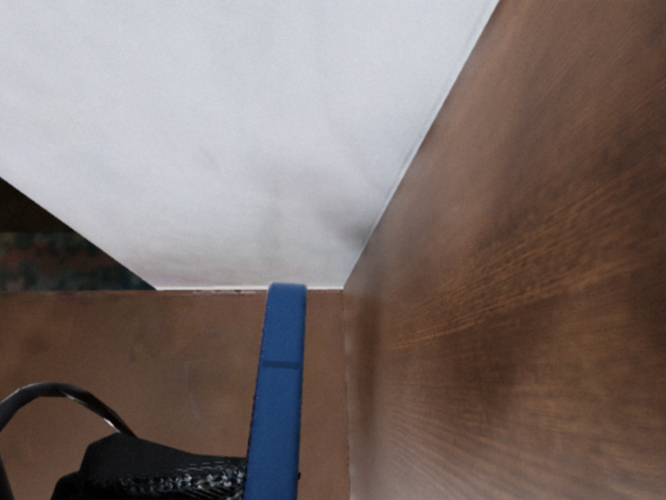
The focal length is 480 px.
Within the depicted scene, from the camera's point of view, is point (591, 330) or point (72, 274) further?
point (72, 274)

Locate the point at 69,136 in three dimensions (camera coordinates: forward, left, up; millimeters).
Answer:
(345, 197, 85)

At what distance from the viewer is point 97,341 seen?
0.841 m

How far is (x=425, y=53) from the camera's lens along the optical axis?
0.891 feet

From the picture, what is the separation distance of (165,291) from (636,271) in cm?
84.0

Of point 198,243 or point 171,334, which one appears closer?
point 198,243

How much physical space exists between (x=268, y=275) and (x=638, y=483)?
691mm

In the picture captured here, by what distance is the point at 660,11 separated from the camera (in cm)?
13.5

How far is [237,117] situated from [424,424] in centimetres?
26.3

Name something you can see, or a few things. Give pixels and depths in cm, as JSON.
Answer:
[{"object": "phone", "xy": [280, 397], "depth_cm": 7.6}]

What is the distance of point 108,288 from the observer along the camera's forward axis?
1136mm

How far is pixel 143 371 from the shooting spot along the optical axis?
2.726ft

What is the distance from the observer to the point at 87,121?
12.86 inches

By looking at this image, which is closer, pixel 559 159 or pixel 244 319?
pixel 559 159

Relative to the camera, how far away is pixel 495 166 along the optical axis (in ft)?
0.785

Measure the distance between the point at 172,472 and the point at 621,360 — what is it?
0.527ft

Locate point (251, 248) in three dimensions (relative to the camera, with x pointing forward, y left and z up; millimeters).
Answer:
(646, 112, 2)

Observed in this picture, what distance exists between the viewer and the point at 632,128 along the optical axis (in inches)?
5.74
